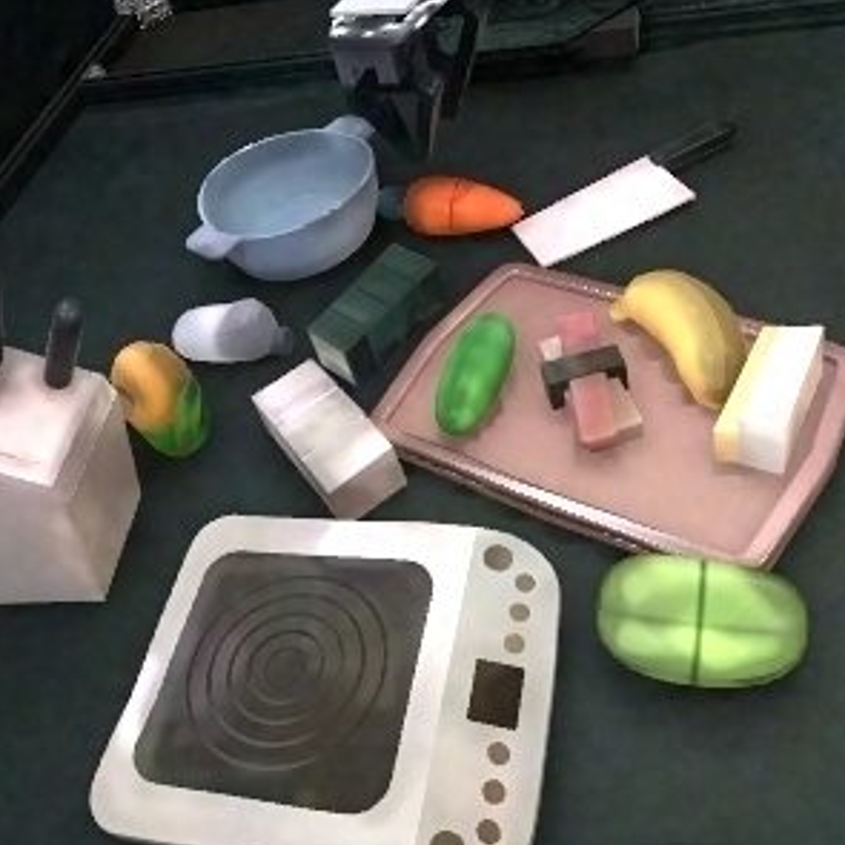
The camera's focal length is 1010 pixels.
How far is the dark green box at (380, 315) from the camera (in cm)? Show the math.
True size ≈ 4.7 cm
Edges: (351, 286), (406, 341)
Size in the image = √((406 - 351)² + (341 - 286)²) = 78 px
Depth = focal length · true size / size in the image = 1010 · 4.7 / 78 = 60.9 cm
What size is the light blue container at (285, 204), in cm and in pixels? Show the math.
True size ≈ 12.6 cm
Edges: (191, 233), (377, 181)
Size in the image = √((377 - 191)² + (233 - 181)²) = 193 px
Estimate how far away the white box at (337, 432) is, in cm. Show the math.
True size ≈ 4.6 cm
Edges: (295, 466), (363, 412)
Size in the image = √((363 - 295)² + (466 - 412)²) = 87 px
Depth = focal length · true size / size in the image = 1010 · 4.6 / 87 = 53.4 cm
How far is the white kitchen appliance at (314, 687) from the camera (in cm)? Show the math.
True size ≈ 18.0 cm
Edges: (145, 661), (549, 725)
Size in the image = √((549 - 145)² + (725 - 661)²) = 409 px
Depth = focal length · true size / size in the image = 1010 · 18.0 / 409 = 44.4 cm
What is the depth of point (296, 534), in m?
0.485
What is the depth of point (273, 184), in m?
0.735
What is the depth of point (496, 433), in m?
0.530
